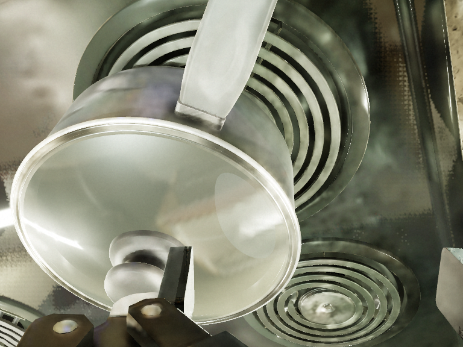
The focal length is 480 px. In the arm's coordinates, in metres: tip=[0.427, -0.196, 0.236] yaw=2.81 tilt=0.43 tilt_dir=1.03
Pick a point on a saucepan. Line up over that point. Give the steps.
Saucepan: pixel (210, 108)
Spot straight below the gripper: (298, 29)
Gap right in the image ~ -0.051 m
Gap up in the image ~ -0.012 m
Image right, in the arm's axes = (cos(yaw), sin(yaw)) = (cos(2.81), sin(2.81)) = (-0.946, 0.326)
Image up, in the arm's axes = (-sin(yaw), cos(yaw)) = (-0.326, -0.946)
Move = gap right * image right + gap up * image up = -0.051 * (-0.946, 0.326) + (-0.012) * (-0.326, -0.946) = (0.052, -0.005) m
Goal = tip + move = (0.427, -0.196) + (0.052, -0.005) = (0.479, -0.201) m
Length of the move = sqrt(0.052**2 + (-0.005)**2) = 0.052 m
Lined up already (within 0.02 m)? 0.052 >= 0.02, so no
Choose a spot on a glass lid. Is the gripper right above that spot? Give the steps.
Glass lid: pixel (64, 202)
Spot straight below the gripper: (298, 29)
Gap right in the image ~ -0.140 m
Gap up in the image ~ -0.073 m
Image right, in the arm's axes = (cos(yaw), sin(yaw)) = (cos(2.81), sin(2.81)) = (-0.946, 0.326)
Image up, in the arm's axes = (-sin(yaw), cos(yaw)) = (-0.326, -0.946)
Move = gap right * image right + gap up * image up = -0.140 * (-0.946, 0.326) + (-0.073) * (-0.326, -0.946) = (0.156, 0.023) m
Goal = tip + move = (0.427, -0.196) + (0.156, 0.023) = (0.583, -0.173) m
Length of the move = sqrt(0.156**2 + 0.023**2) = 0.158 m
Lined up (within 0.02 m)? 0.158 >= 0.02, so no
